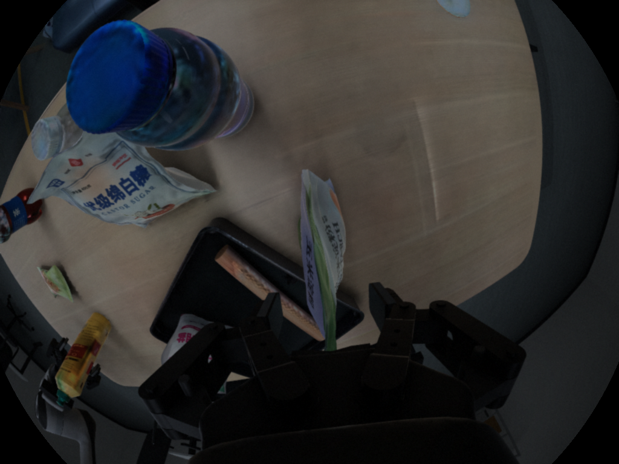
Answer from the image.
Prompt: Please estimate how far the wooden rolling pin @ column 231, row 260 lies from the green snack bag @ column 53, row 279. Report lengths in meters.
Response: about 0.437 meters

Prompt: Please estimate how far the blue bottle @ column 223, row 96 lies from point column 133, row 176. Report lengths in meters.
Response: about 0.112 meters

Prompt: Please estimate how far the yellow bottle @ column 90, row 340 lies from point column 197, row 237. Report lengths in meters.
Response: about 0.374 meters

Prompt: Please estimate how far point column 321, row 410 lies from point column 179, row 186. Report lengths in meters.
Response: about 0.199 meters

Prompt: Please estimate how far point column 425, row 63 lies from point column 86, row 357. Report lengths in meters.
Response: about 0.739 meters

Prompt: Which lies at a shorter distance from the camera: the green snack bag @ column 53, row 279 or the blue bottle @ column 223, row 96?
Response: the blue bottle

